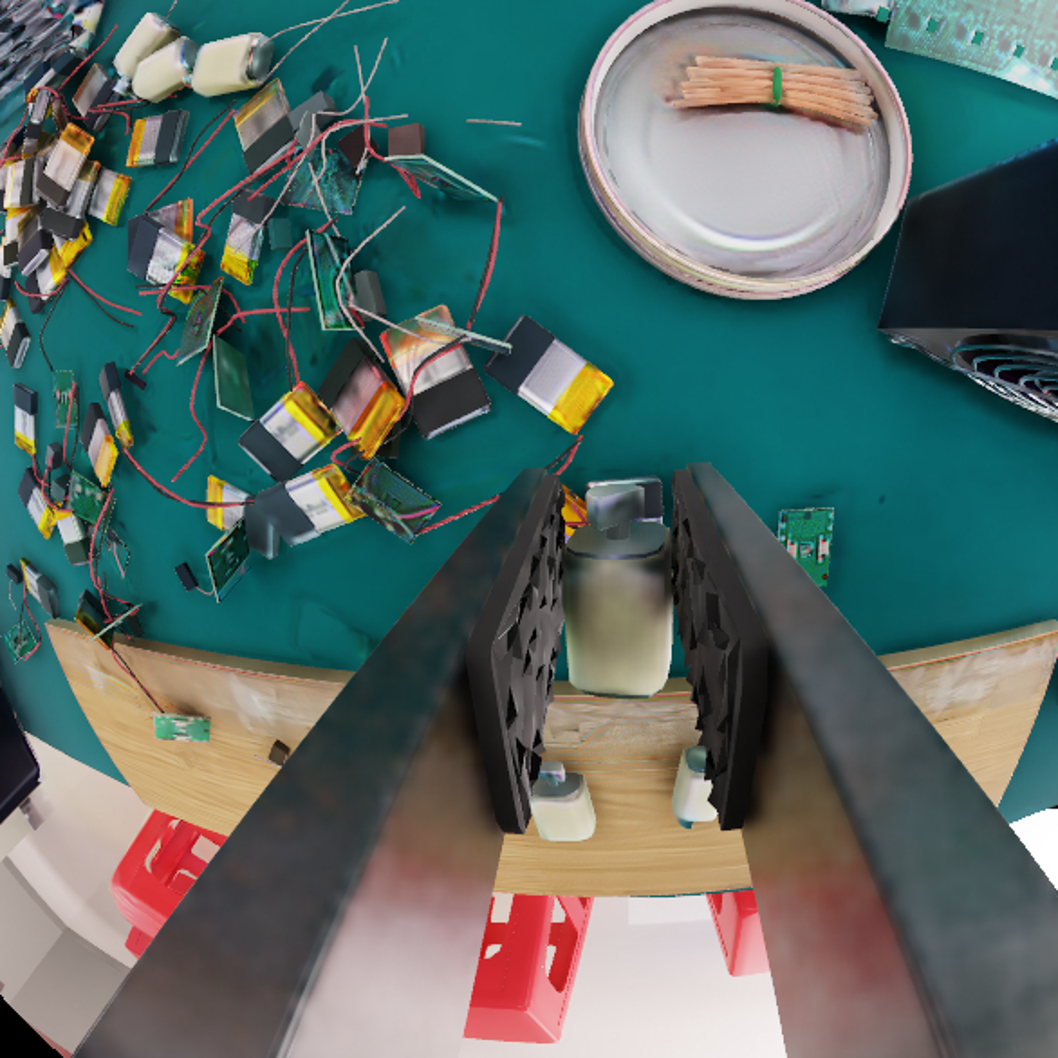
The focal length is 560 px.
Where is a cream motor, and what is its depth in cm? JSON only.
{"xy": [634, 585], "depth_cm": 7.8}
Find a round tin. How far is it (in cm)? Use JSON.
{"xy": [773, 92], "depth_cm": 12.2}
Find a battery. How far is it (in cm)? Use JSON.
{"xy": [53, 177], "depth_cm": 11.9}
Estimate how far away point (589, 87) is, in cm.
11.7
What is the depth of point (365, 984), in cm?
1.5
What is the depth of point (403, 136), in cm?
13.2
